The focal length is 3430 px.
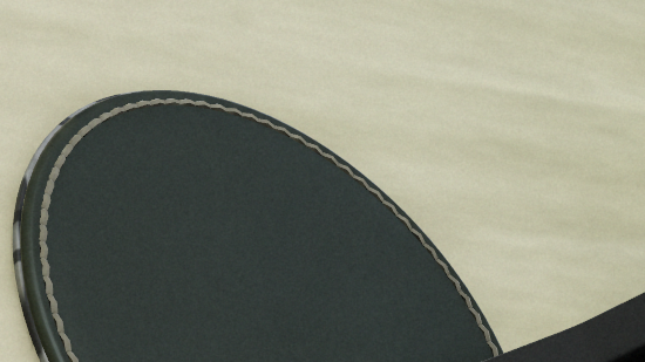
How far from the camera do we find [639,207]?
0.66 m

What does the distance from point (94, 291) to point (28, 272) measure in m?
0.01

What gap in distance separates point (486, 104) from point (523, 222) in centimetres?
2.7

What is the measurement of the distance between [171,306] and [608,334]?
0.07m

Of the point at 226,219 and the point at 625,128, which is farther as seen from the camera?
the point at 625,128

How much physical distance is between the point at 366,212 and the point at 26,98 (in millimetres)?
68

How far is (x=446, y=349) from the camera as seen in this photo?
584mm

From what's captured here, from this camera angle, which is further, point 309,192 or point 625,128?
point 625,128

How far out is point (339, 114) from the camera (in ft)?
2.01

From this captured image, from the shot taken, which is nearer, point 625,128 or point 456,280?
point 456,280

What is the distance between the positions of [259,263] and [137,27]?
0.169 feet

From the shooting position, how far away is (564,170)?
64.8 centimetres

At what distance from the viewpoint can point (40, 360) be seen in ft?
1.72

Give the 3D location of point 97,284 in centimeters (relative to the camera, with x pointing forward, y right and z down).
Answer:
(53.7, -3.5, 1.6)

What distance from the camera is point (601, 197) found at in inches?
25.60

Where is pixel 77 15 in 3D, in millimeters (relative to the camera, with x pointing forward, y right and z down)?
(581, -41, -28)

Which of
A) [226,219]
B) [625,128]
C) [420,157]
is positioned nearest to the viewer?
[226,219]

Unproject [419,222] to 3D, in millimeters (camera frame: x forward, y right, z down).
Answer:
(608, 17, 7)

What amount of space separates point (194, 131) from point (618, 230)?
107 mm

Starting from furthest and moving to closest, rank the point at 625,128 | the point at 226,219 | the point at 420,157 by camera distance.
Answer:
the point at 625,128 > the point at 420,157 > the point at 226,219

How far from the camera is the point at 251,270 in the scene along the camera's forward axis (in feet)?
1.85

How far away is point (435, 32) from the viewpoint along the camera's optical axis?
0.65 meters

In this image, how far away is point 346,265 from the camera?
1.903 feet
